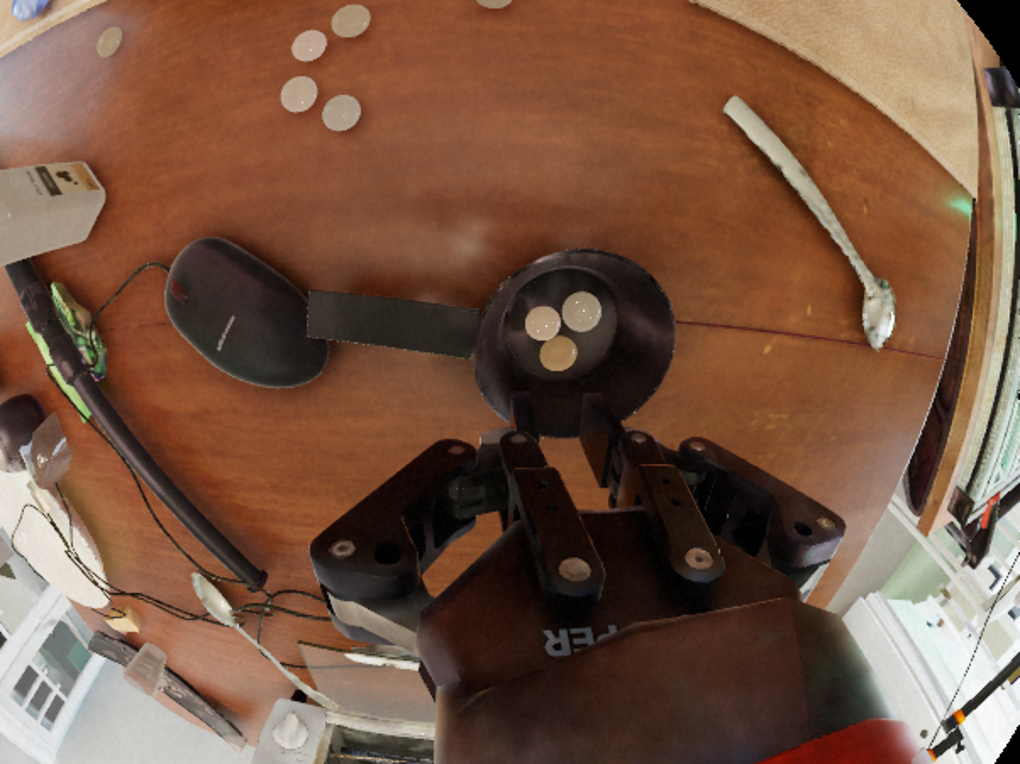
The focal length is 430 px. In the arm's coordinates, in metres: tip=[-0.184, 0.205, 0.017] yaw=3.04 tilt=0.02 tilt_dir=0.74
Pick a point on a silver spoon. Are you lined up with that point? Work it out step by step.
Silver spoon: pixel (880, 322)
Going straight down, the gripper lands at: (537, 363)
Error right in the image ≈ 0.232 m
Error up in the image ≈ 0.045 m
Image right, in the arm's axes = (cos(yaw), sin(yaw)) = (cos(3.04), sin(3.04)) = (-0.995, 0.101)
Image up, in the arm's axes = (-sin(yaw), cos(yaw)) = (-0.101, -0.995)
Move = error right × image right + error up × image up = 0.232 × (-0.995, 0.101) + 0.045 × (-0.101, -0.995) = (-0.235, -0.021) m
New position = tip + move = (-0.184, 0.205) + (-0.235, -0.021) = (-0.419, 0.184) m
Distance to move = √((-0.235)² + (-0.021)²) = 0.236 m
Lined up (within 0.02 m)? 0.236 ≥ 0.02, so no
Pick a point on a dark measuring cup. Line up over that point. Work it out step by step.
Dark measuring cup: pixel (632, 351)
Going straight down, the gripper lands at: (537, 363)
Error right in the image ≈ 0.046 m
Error up in the image ≈ 0.014 m
Image right, in the arm's axes = (cos(yaw), sin(yaw)) = (cos(3.04), sin(3.04)) = (-0.995, 0.101)
Image up, in the arm's axes = (-sin(yaw), cos(yaw)) = (-0.101, -0.995)
Move = error right × image right + error up × image up = 0.046 × (-0.995, 0.101) + 0.014 × (-0.101, -0.995) = (-0.047, -0.009) m
New position = tip + move = (-0.184, 0.205) + (-0.047, -0.009) = (-0.231, 0.196) m
Distance to move = √((-0.047)² + (-0.009)²) = 0.048 m
Lined up to begin with (within 0.02 m)? 0.048 ≥ 0.02, so no
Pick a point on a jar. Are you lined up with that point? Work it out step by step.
Jar: pixel (36, 222)
Going straight down, the gripper lands at: (537, 363)
Error right in the image ≈ -0.273 m
Error up in the image ≈ 0.112 m
Image right, in the arm's axes = (cos(yaw), sin(yaw)) = (cos(3.04), sin(3.04)) = (-0.995, 0.101)
Image up, in the arm's axes = (-sin(yaw), cos(yaw)) = (-0.101, -0.995)
Move = error right × image right + error up × image up = -0.273 × (-0.995, 0.101) + 0.112 × (-0.101, -0.995) = (0.260, -0.139) m
New position = tip + move = (-0.184, 0.205) + (0.260, -0.139) = (0.076, 0.066) m
Distance to move = √(0.260² + (-0.139)²) = 0.295 m
Lined up (within 0.02 m)? 0.295 ≥ 0.02, so no
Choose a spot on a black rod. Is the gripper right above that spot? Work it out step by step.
Black rod: pixel (187, 512)
Going straight down, the gripper lands at: (537, 363)
Error right in the image ≈ -0.238 m
Error up in the image ≈ -0.100 m
Image right, in the arm's axes = (cos(yaw), sin(yaw)) = (cos(3.04), sin(3.04)) = (-0.995, 0.101)
Image up, in the arm's axes = (-sin(yaw), cos(yaw)) = (-0.101, -0.995)
Move = error right × image right + error up × image up = -0.238 × (-0.995, 0.101) + (-0.100) × (-0.101, -0.995) = (0.247, 0.075) m
New position = tip + move = (-0.184, 0.205) + (0.247, 0.075) = (0.063, 0.280) m
Distance to move = √(0.247² + 0.075²) = 0.258 m
Lined up (within 0.02 m)? 0.258 ≥ 0.02, so no
